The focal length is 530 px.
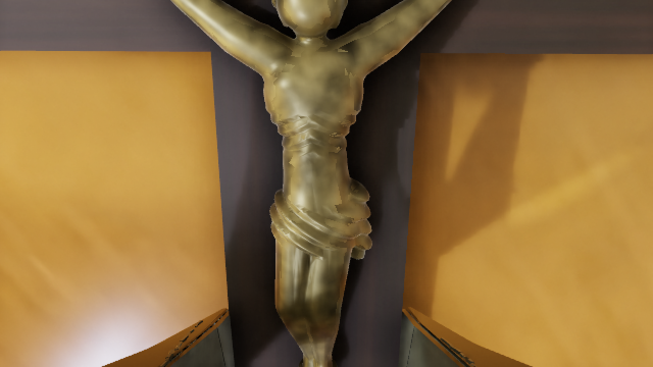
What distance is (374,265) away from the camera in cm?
10.8

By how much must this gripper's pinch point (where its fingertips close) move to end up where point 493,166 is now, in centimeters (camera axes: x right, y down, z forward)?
(4.3, -3.1, 1.0)

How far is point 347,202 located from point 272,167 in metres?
0.017

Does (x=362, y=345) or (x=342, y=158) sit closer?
(x=342, y=158)

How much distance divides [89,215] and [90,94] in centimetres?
3.0

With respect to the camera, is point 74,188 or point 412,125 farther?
point 74,188

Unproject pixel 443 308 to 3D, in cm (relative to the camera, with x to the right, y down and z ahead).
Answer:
(3.1, 3.3, 14.0)

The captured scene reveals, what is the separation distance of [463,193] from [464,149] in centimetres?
1.1

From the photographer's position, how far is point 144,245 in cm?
13.3

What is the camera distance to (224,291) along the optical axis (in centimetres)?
13.8

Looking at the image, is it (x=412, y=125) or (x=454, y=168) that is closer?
(x=412, y=125)

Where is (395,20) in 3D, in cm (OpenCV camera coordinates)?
(1.1, -2.6, 8.3)

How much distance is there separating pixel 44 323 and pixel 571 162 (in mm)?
141

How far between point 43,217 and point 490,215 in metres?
0.111

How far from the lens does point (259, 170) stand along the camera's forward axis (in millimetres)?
100

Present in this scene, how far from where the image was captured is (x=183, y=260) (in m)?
0.135

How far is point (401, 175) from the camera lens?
10.1 centimetres

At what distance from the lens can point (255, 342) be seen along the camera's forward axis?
0.115 m

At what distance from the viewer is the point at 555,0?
0.089 metres

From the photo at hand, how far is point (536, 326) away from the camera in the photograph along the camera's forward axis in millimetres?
143

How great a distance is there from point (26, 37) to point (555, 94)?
0.359 ft

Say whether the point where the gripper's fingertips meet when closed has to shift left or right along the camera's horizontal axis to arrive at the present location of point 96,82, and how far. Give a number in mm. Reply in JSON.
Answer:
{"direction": "left", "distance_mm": 50}

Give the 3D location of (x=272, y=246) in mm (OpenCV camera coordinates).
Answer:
(-11, 13, 106)

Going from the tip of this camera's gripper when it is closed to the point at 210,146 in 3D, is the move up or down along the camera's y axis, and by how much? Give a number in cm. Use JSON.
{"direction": "up", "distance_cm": 3.5}

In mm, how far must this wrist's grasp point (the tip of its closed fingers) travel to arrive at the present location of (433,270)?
36
